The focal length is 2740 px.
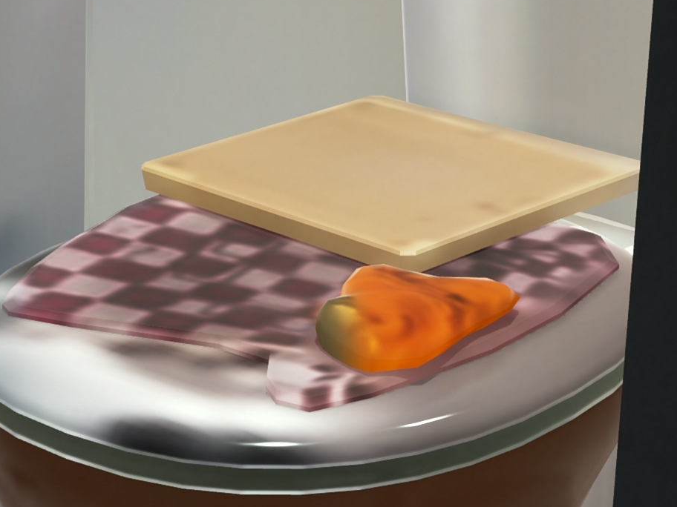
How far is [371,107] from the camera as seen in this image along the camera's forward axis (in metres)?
1.921

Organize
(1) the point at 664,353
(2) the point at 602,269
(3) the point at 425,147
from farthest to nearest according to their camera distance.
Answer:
1. (3) the point at 425,147
2. (2) the point at 602,269
3. (1) the point at 664,353

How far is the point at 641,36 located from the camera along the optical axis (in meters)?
1.812

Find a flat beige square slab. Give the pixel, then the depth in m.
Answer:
(393,204), 1.726 m

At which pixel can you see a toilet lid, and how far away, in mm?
(24, 363), 1518 mm

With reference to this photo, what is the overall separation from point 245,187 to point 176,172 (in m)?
0.052

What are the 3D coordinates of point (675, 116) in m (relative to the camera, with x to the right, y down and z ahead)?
(0.155, -0.063, 1.261)

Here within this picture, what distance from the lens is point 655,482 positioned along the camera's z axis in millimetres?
1322

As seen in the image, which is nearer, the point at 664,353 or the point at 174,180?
the point at 664,353

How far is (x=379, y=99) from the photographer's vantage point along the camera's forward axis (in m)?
1.938

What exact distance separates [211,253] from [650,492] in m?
0.434

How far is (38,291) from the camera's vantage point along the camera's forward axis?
160.4 cm

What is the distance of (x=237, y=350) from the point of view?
1540 millimetres

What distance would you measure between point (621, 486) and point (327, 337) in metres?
0.250

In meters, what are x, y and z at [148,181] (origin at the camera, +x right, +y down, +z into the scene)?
(-0.124, -0.046, 1.779)

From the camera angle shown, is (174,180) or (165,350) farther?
(174,180)

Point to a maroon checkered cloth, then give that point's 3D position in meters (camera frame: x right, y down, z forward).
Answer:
[209, 282], at (-0.077, 0.017, 1.629)

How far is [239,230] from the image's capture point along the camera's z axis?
1.716 metres

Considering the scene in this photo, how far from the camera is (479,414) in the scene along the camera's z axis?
4.873 feet

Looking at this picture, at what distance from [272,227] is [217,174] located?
2.89 inches
